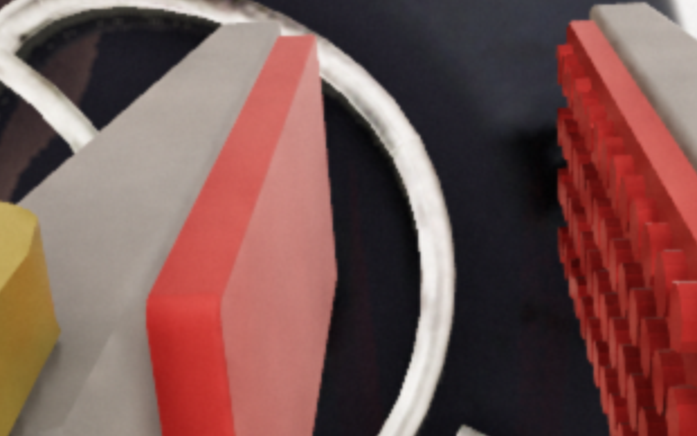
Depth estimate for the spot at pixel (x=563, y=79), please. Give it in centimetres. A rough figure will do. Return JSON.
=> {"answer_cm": 10}
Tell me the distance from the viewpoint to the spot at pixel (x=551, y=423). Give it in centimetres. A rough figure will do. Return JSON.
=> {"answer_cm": 12}
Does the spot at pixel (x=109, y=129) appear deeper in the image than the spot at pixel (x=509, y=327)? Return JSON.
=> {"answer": false}
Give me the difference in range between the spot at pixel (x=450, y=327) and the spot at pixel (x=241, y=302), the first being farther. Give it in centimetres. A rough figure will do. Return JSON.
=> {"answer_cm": 6}
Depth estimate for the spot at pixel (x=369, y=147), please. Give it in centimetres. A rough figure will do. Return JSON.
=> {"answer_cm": 12}
